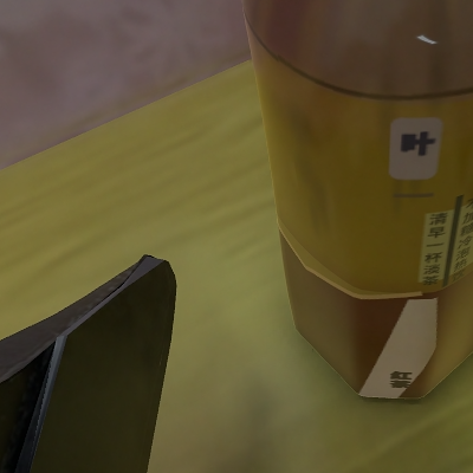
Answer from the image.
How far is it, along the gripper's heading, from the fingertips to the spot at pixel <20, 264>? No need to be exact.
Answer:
2 inches
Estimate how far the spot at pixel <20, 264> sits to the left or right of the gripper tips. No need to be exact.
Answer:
left 5 inches
